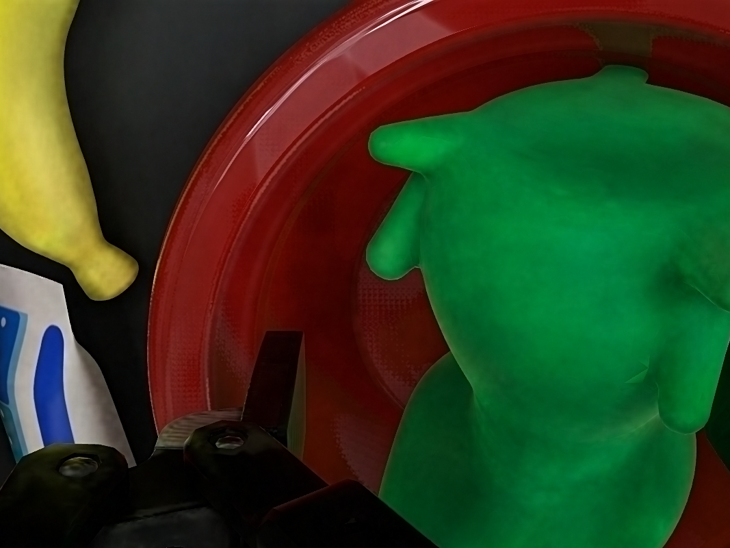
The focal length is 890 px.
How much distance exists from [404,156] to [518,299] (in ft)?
0.106

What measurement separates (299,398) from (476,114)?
0.193 ft

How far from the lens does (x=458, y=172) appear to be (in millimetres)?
147

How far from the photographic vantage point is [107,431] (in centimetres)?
21.7

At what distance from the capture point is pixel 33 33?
18.8cm

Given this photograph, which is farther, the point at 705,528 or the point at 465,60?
the point at 705,528

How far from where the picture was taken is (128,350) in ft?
0.792

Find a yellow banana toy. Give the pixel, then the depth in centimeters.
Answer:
(23, 136), 19.4 centimeters

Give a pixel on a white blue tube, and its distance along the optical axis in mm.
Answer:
[22,355], 212 mm

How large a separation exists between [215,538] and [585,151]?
0.086 metres

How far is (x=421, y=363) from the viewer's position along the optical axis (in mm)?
239

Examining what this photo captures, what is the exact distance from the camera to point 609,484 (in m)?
0.179

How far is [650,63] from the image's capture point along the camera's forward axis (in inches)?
6.97

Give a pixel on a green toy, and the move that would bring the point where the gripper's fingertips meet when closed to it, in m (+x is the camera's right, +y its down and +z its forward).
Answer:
(565,233), offset (0.004, -0.023, -0.041)

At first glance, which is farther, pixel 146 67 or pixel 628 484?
pixel 146 67

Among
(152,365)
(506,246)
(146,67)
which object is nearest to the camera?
(506,246)

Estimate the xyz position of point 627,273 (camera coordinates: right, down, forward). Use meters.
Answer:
(0.039, 0.000, 0.132)

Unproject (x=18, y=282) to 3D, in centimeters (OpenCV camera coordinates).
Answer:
(-8.3, 0.2, 21.2)

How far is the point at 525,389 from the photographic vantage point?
5.80 inches

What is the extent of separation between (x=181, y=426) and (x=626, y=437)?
0.084 metres
